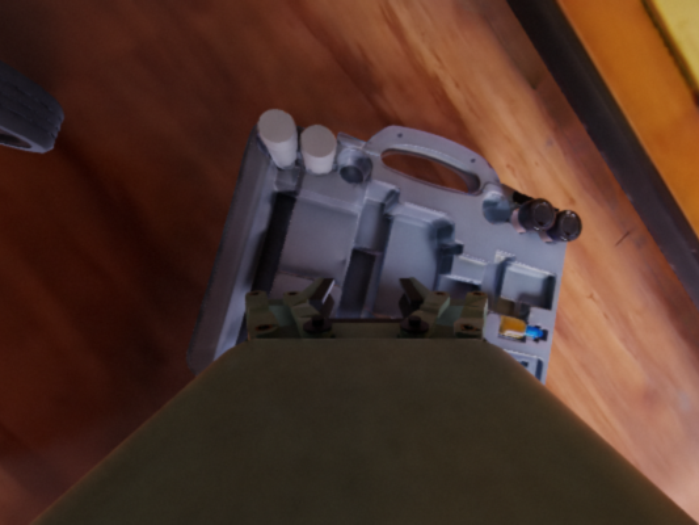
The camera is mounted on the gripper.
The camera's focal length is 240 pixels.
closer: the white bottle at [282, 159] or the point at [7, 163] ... The white bottle at [282, 159]
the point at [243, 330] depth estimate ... 26.8 cm
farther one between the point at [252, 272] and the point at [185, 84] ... The point at [185, 84]
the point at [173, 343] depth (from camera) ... 30.4 cm
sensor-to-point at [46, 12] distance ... 30.4 cm
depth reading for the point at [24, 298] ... 29.0 cm
